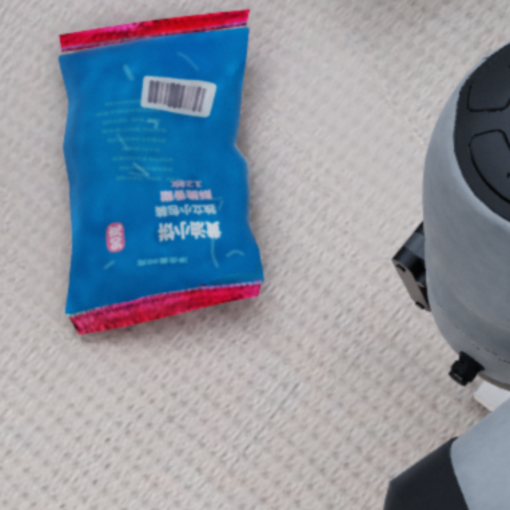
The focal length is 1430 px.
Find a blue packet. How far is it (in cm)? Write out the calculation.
Pixel: (126, 118)
Opposite edges: (149, 20), (166, 316)
Apparent size = sqrt((166 - 149)^2 + (316 - 20)^2) = 296 px
Physical size ≈ 18.6 cm
Depth = focal length * physical size / apparent size = 1430 * 18.6 / 296 = 89.9 cm
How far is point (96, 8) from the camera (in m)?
0.916
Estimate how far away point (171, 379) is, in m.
0.839
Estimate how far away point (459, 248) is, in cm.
44.3
